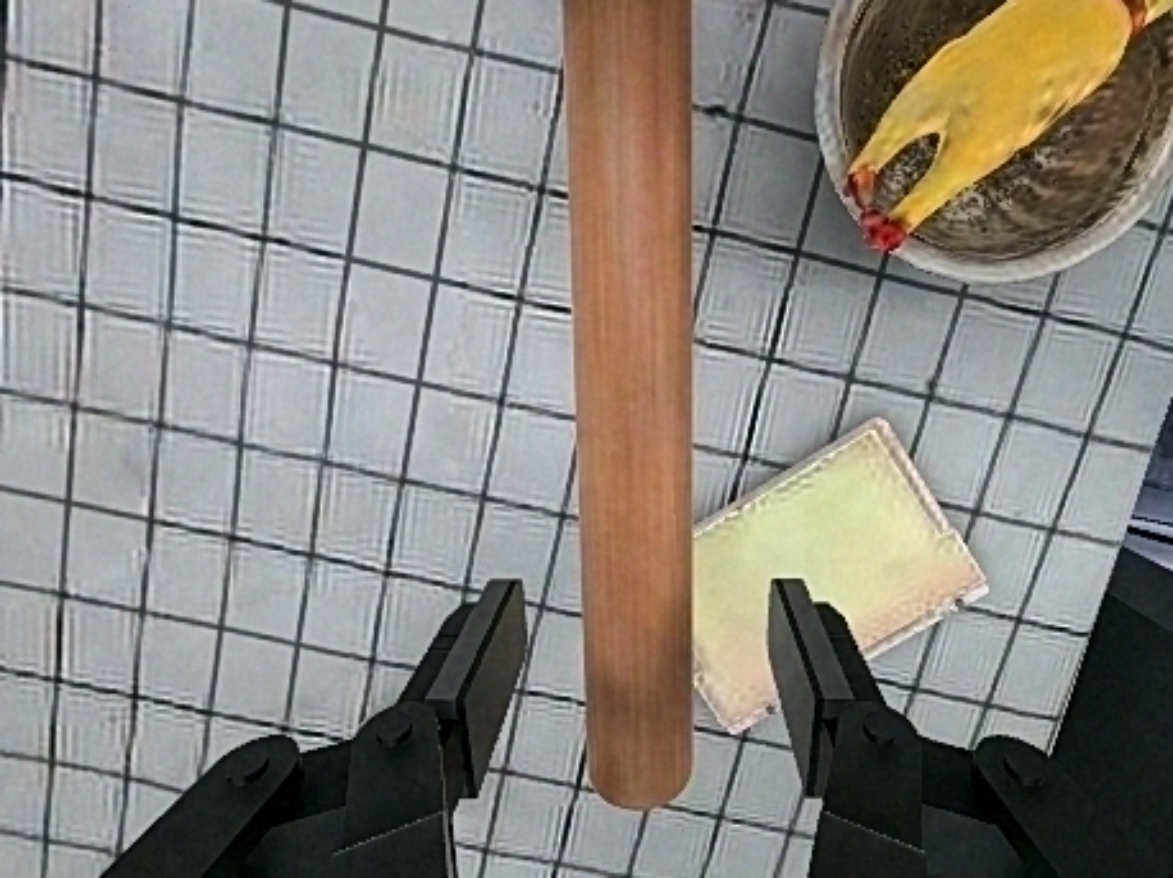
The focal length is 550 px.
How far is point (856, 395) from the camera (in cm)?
25.2
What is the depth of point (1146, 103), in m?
0.201
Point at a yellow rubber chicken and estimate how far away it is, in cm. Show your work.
Position in the image: (1015, 57)
Endpoints: (1003, 5), (1079, 102)
Span in the image = √((1079 - 1003)² + (102 - 5)²) = 123 px
Physical span ≈ 3.8 cm
Depth = focal length × physical span / span in the image = 550 × 3.8 / 123 = 17.0 cm
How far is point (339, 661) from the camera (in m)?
0.273
